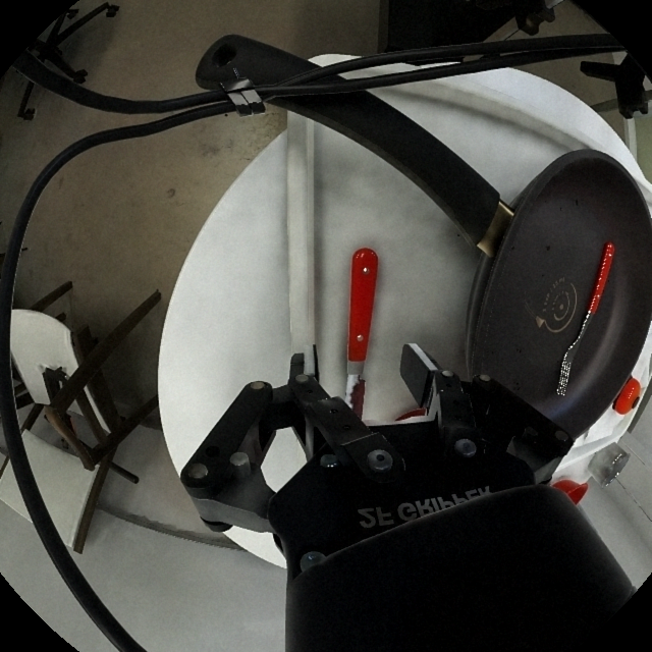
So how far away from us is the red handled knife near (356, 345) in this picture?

21.3cm.

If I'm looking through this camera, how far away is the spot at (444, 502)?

6.0cm.

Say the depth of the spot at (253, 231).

19.3cm.

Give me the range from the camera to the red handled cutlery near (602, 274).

20.2cm.

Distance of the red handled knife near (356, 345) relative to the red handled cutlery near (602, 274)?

29.5cm.

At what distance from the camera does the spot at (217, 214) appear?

18.6cm.

